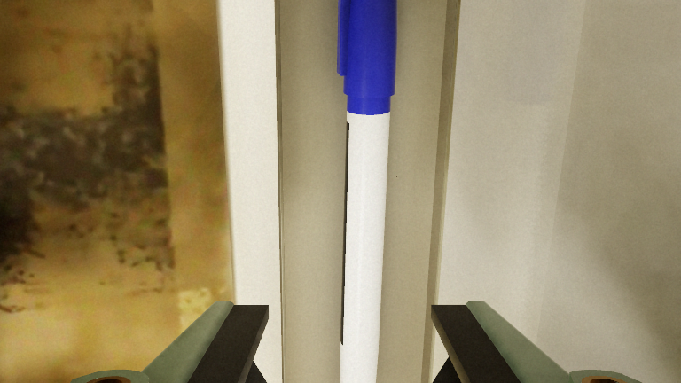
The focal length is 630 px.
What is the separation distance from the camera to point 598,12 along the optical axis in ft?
0.393

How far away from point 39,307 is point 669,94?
1081 mm

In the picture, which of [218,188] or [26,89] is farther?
[218,188]

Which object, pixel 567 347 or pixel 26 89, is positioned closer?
pixel 567 347

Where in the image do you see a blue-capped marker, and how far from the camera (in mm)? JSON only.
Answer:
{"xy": [371, 102], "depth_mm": 170}

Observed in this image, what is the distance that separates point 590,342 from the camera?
0.433 feet

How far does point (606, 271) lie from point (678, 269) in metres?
0.019

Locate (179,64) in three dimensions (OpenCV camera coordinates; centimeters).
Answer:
(-24.2, -19.1, 94.8)

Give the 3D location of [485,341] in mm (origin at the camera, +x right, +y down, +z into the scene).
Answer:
(26, 27, 112)

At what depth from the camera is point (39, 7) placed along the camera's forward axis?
0.868 meters

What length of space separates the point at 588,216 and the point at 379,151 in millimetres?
64

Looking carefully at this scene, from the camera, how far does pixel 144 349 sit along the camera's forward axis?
1.100 meters

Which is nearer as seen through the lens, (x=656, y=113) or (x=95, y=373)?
(x=95, y=373)

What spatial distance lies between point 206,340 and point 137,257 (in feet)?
3.212

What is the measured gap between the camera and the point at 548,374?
0.095 metres

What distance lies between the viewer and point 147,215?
1016 millimetres

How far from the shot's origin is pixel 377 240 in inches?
7.32

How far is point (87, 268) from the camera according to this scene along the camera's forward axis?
1.018 m
